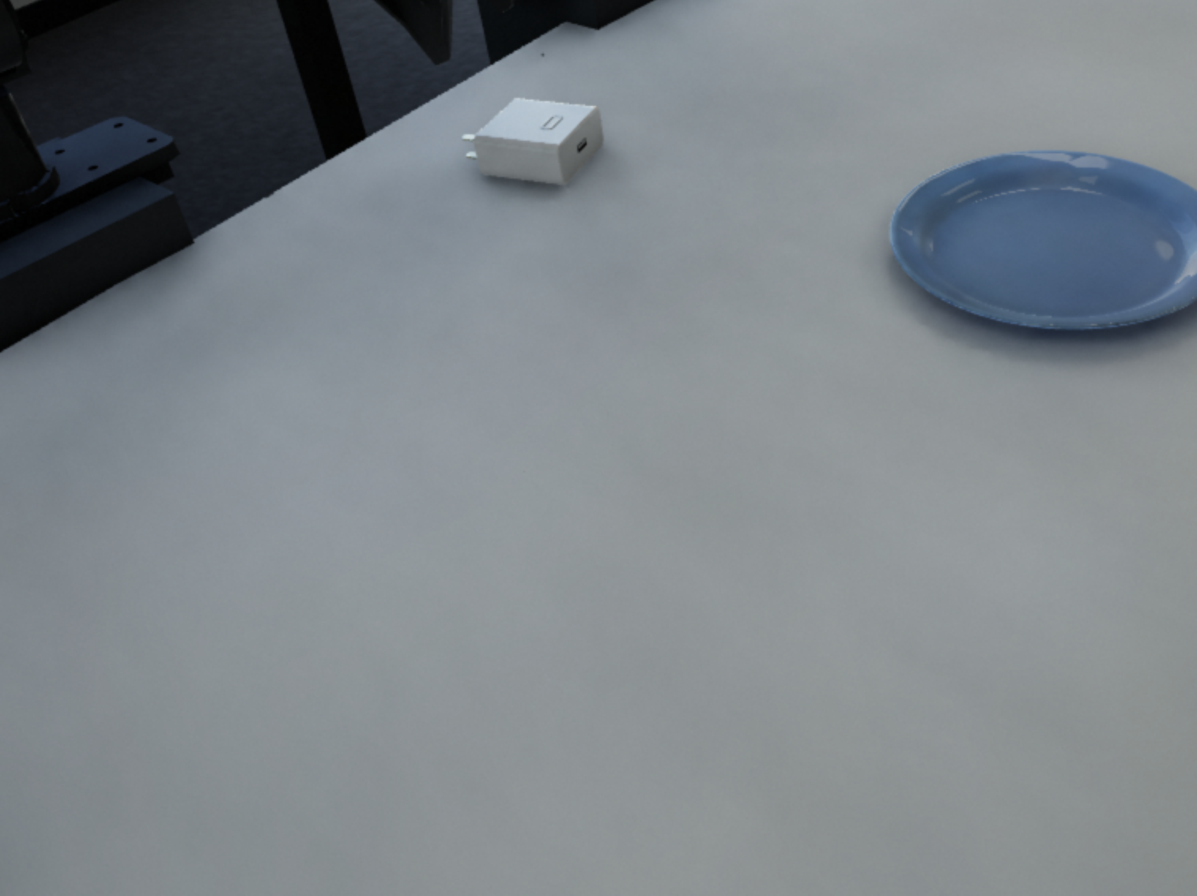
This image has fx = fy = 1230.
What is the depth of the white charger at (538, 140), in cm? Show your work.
Actual span: about 8.3 cm
Opposite edges: (470, 134), (600, 147)
Span in the image = sqrt((600 - 470)^2 + (147 - 134)^2) = 131 px
Depth = focal length * actual span / span in the image = 1230 * 8.3 / 131 = 77.9 cm
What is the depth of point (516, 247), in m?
0.71
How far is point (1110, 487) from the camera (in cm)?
52.2
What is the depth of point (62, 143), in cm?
76.7
